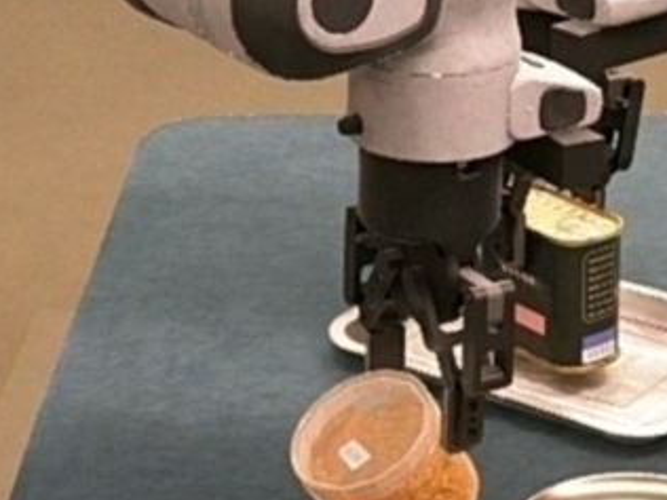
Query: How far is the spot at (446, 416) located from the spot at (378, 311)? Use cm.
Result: about 8 centimeters
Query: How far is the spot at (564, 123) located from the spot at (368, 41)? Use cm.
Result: about 15 centimeters
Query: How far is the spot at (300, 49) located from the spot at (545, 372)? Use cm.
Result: about 45 centimeters
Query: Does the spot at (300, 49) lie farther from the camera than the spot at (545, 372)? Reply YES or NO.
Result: NO
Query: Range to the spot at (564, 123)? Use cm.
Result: about 120 centimeters
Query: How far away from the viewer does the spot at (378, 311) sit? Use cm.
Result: about 127 centimeters
